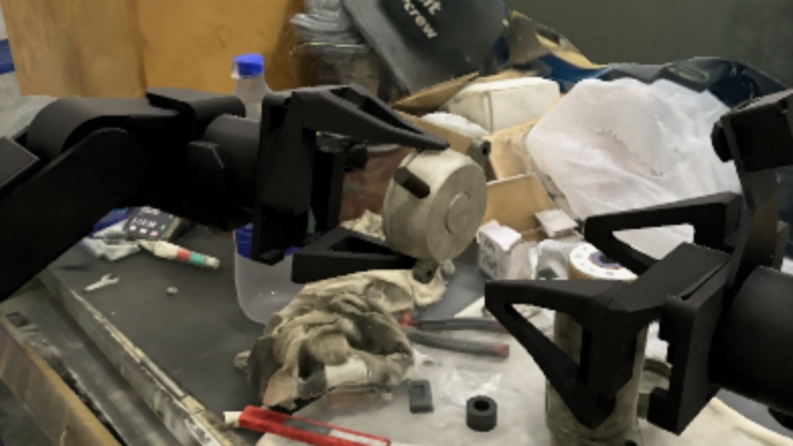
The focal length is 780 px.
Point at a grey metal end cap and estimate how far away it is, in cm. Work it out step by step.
Pixel: (437, 226)
Edge pixels: (431, 281), (437, 150)
Apparent size = sqrt((437 - 431)^2 + (281 - 150)^2) = 131 px
Real size: about 7.4 cm
Depth = focal length * real size / apparent size = 780 * 7.4 / 131 = 44.1 cm
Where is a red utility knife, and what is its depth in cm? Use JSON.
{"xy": [337, 436], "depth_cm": 62.4}
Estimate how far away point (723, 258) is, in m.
0.33
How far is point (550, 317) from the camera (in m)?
0.78
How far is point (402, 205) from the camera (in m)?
0.42
